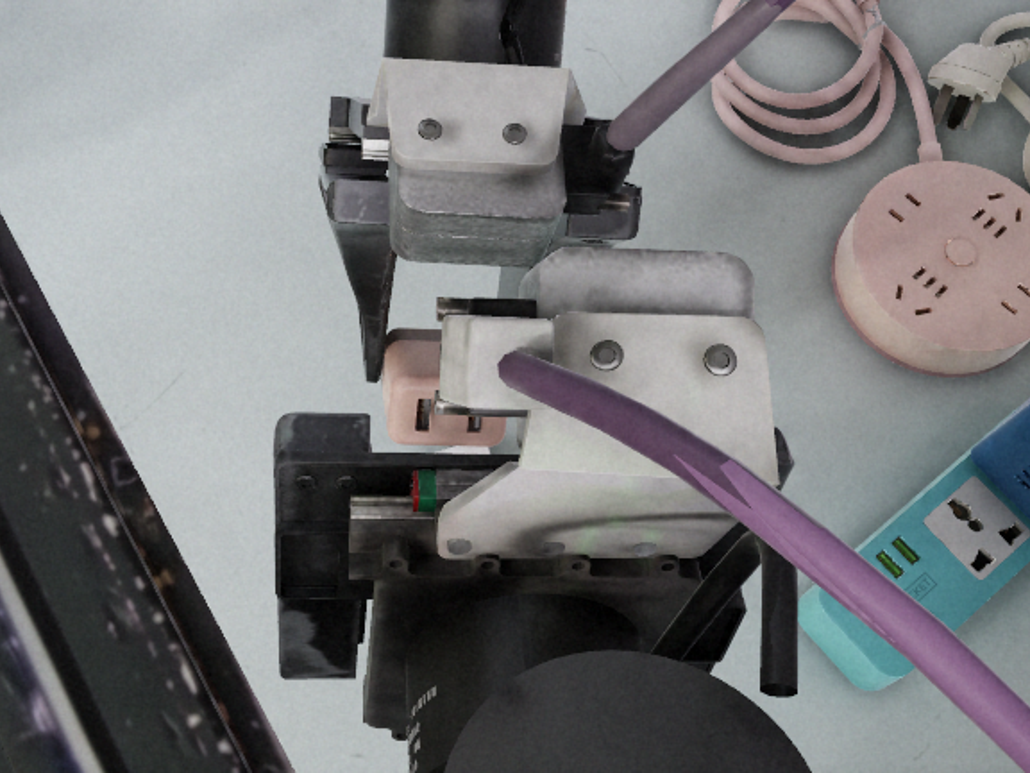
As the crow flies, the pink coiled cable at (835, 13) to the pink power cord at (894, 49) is 3.6 cm.
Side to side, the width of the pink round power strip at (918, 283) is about 10.6 cm.
